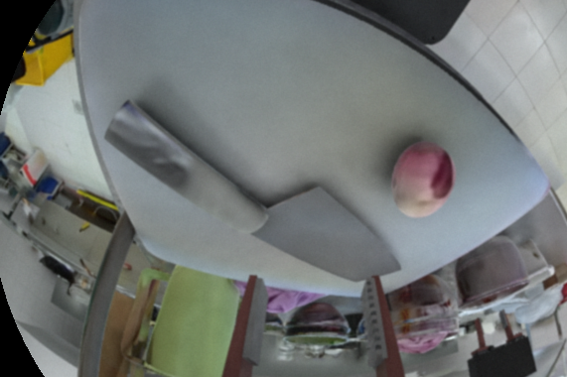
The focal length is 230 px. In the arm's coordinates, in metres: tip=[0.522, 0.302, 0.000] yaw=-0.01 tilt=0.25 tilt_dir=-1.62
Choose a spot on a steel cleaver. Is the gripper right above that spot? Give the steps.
Steel cleaver: at (318, 227)
Where the gripper would land: (316, 201)
Error right in the image ≈ 0.001 m
Error up in the image ≈ -0.033 m
Image right, in the arm's axes = (cos(yaw), sin(yaw)) = (cos(-0.01), sin(-0.01)) = (1.000, -0.010)
Image up, in the arm's axes = (-sin(yaw), cos(yaw)) = (0.010, 1.000)
Move = error right × image right + error up × image up = 0.001 × (1.000, -0.010) + (-0.033) × (0.010, 1.000) = (0.001, -0.033) m
New position = tip + move = (0.522, 0.302) + (0.001, -0.033) = (0.523, 0.269) m
Distance to move = √(0.001² + (-0.033)²) = 0.033 m
Lined up (within 0.02 m)? 0.033 ≥ 0.02, so no
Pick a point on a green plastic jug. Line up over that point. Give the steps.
Green plastic jug: at (199, 306)
Where the gripper would land: (316, 201)
Error right in the image ≈ -0.189 m
Error up in the image ≈ -0.231 m
Image right, in the arm's axes = (cos(yaw), sin(yaw)) = (cos(-0.01), sin(-0.01)) = (1.000, -0.010)
Image up, in the arm's axes = (-sin(yaw), cos(yaw)) = (0.010, 1.000)
Move = error right × image right + error up × image up = -0.189 × (1.000, -0.010) + (-0.231) × (0.010, 1.000) = (-0.191, -0.229) m
New position = tip + move = (0.522, 0.302) + (-0.191, -0.229) = (0.331, 0.073) m
Distance to move = √((-0.191)² + (-0.229)²) = 0.298 m
Already lined up (within 0.02 m)? 0.298 ≥ 0.02, so no
